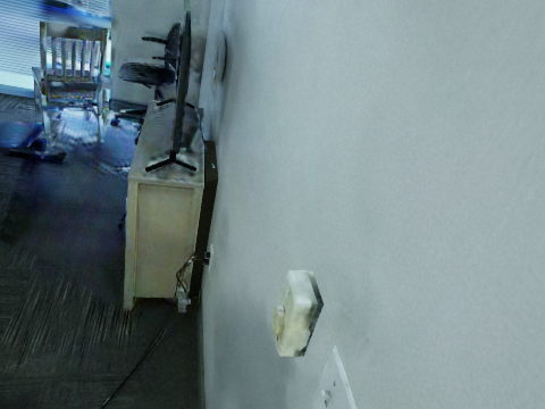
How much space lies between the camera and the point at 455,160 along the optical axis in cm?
35.3

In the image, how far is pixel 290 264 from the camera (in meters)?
0.78

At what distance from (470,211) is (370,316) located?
0.623 feet

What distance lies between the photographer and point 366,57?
0.55 m

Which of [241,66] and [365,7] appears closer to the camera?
[365,7]

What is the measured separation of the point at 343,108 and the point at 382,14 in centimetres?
13.5

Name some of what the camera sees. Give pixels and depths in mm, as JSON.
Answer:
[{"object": "thin dark upright panel", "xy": [183, 72], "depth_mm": 1754}, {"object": "thermostat dial", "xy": [278, 324], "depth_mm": 643}]

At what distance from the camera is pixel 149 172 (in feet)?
6.14

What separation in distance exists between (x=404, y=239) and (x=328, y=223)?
0.21 meters

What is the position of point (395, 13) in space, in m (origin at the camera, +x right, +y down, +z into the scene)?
(0.140, -0.217, 0.484)

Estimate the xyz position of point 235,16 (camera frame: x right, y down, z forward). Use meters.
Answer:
(-0.162, -0.837, 1.956)

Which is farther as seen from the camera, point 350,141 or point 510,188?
point 350,141

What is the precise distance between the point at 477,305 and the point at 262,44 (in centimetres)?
109.6

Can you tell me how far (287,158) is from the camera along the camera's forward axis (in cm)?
86.9

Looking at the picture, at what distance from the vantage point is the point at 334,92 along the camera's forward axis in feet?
2.13

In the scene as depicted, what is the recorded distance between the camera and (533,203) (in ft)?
0.89

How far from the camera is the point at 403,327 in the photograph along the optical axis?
40.5 centimetres

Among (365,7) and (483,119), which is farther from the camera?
(365,7)
